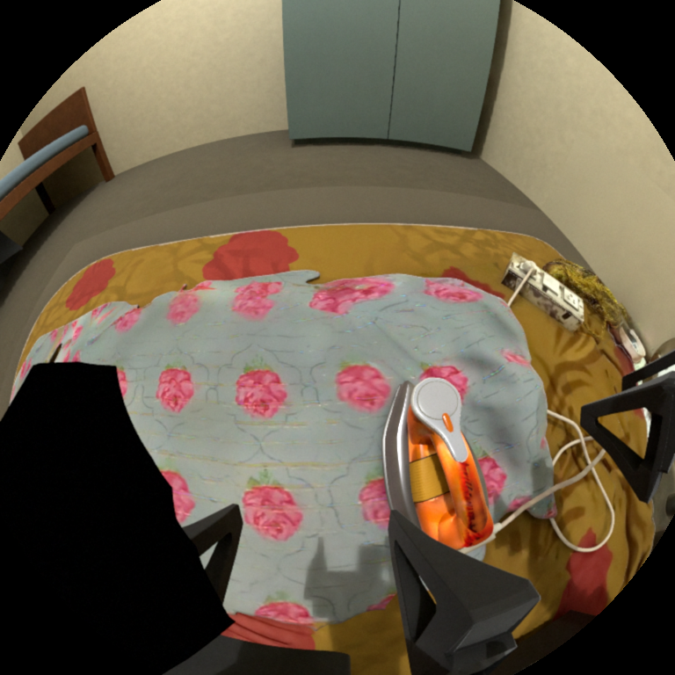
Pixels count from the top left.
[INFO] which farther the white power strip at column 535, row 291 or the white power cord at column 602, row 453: the white power strip
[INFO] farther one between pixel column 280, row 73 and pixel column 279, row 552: pixel column 280, row 73
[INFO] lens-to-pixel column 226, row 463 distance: 30 cm
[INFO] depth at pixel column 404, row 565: 8 cm
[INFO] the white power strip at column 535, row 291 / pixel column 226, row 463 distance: 64 cm
